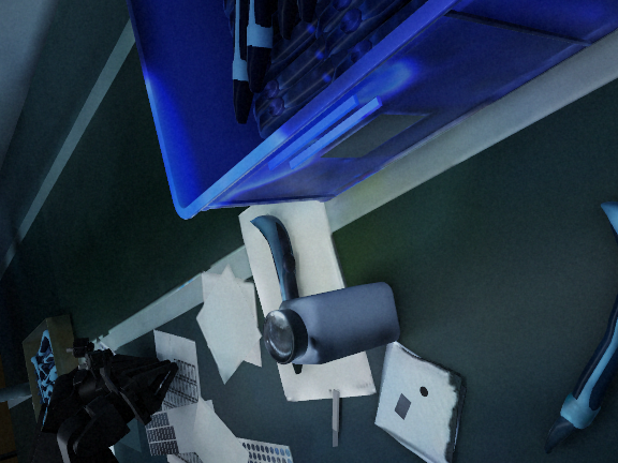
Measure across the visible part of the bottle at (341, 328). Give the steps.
True span ≈ 6.0 cm
Opposite edges: (334, 290), (347, 355)
Span in the image = √((347 - 334)² + (355 - 290)²) = 66 px
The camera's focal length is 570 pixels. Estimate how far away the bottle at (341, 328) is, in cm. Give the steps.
Depth = focal length · true span / span in the image = 570 · 6.0 / 66 = 51.8 cm
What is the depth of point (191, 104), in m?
0.57
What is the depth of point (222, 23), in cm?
62.7
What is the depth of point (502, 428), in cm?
47.7
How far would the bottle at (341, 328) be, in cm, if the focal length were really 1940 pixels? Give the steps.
Depth = focal length · true span / span in the image = 1940 · 6.0 / 66 = 176.4 cm
